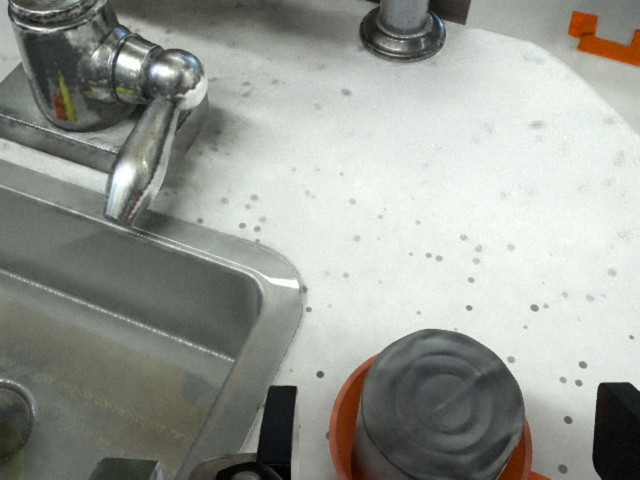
How much do the fingers need to go left or right to get in line with the tap lever seen at [133, 188]?
1: 0.100 metres to the left
2: 0.100 metres to the right
1: 0.100 metres to the left

Can you tell me the distance from the gripper's fingers to the spot at [50, 107]?
1: 0.111 metres
2: 0.209 metres
3: 0.395 metres
2: 0.209 metres

Find the gripper-frame vertical offset from the pointing axis to the tap lever seen at [133, 188].
1: 0.034 metres up
2: 0.034 metres down
1: 0.034 metres up

Give me the fingertip distance to the spot at [157, 52].
1: 0.366 metres
2: 0.189 metres
3: 0.097 metres
2: 0.189 metres

You're trying to reach the spot at [273, 346]. Move left or right?
1: left
2: right
1: left

Compute the depth of the tap lever seen at [133, 188] in camera coordinates.
1: 0.523 metres
2: 0.371 metres
3: 0.264 metres
3: 0.264 metres

would 0.048 metres of forward travel leave the gripper short of the spot at [273, 346]
1: No
2: Yes
2: Yes

